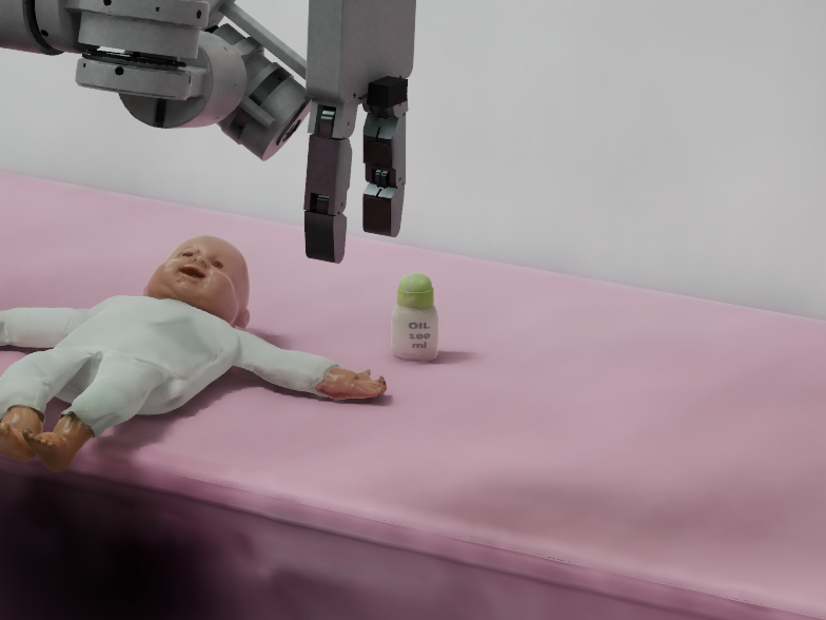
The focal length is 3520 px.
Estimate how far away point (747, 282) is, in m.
4.260
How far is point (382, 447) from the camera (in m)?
3.746
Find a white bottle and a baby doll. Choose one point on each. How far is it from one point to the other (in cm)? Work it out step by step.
White bottle: pixel (415, 342), depth ≈ 400.8 cm
Baby doll: pixel (159, 370), depth ≈ 380.5 cm
Offset across the image ≈ 27.1 cm
Depth offset = 400.8 - 380.5 = 20.3 cm
Distance = sqrt(offset across the image^2 + depth offset^2) = sqrt(27.1^2 + 20.3^2) = 33.9 cm
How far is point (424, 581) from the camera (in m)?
3.585
